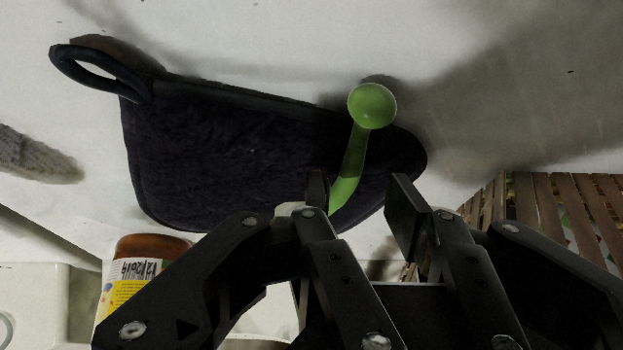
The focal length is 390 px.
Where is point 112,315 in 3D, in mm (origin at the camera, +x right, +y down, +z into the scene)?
(-41, 29, 79)

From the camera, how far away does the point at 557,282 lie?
107 mm

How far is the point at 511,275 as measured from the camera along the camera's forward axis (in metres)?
0.12

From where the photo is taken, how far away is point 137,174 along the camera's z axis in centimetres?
21.9

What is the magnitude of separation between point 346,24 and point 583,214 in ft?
0.56

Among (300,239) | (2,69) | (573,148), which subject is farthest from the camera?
(573,148)

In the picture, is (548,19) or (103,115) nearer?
(548,19)

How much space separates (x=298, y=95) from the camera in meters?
0.17

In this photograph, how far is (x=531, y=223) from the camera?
0.670 feet

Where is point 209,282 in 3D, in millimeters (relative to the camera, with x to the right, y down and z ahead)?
(-25, 26, 94)

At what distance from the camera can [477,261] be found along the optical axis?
0.10 metres

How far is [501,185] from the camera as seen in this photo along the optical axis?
0.23m

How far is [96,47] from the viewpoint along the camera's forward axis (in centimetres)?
14.6

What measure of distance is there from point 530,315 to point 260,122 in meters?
0.12

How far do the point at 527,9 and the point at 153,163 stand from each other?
17.3 centimetres

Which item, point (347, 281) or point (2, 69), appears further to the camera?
point (2, 69)

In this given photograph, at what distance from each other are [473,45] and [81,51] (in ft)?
0.46
